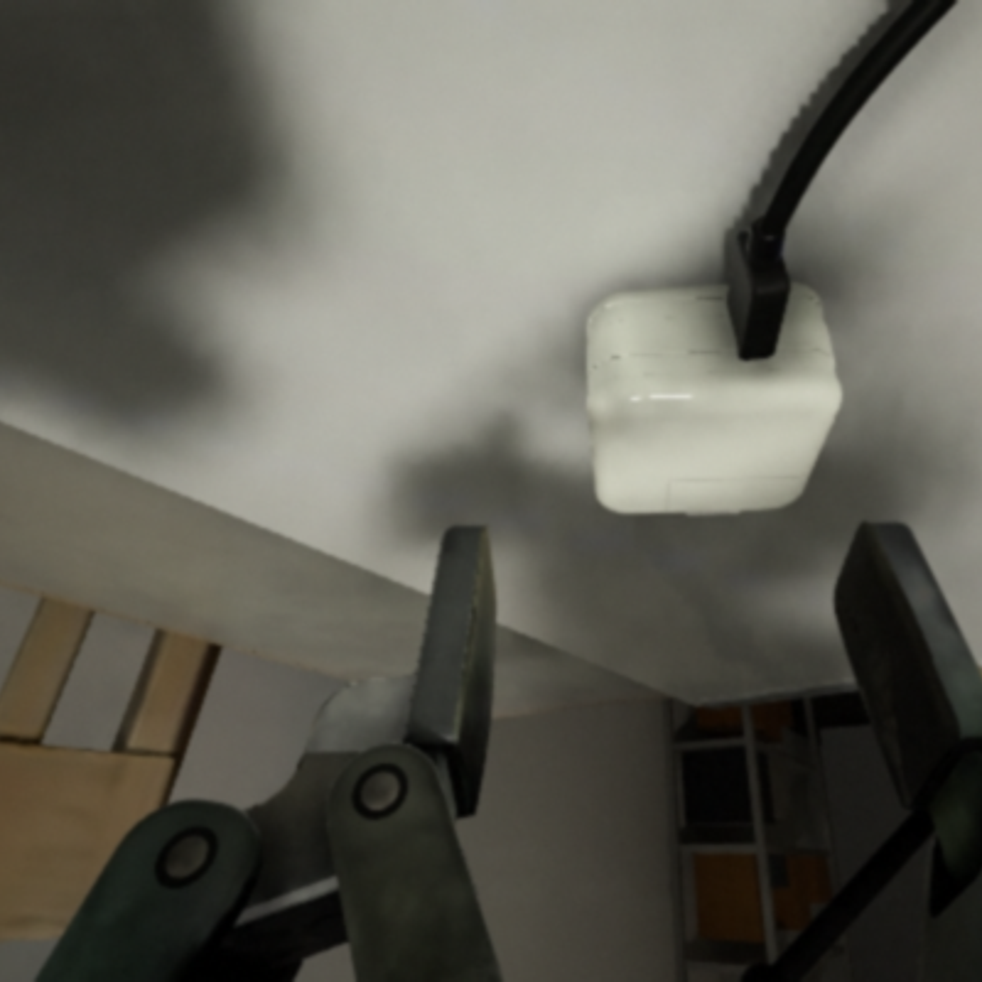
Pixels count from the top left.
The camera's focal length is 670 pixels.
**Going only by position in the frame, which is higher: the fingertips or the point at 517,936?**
The fingertips

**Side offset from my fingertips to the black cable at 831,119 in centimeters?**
1.6 cm to the right

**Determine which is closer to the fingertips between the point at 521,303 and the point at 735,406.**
The point at 735,406

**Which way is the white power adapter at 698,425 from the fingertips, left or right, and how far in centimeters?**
0.6 cm to the right

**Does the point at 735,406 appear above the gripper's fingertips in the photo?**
Yes

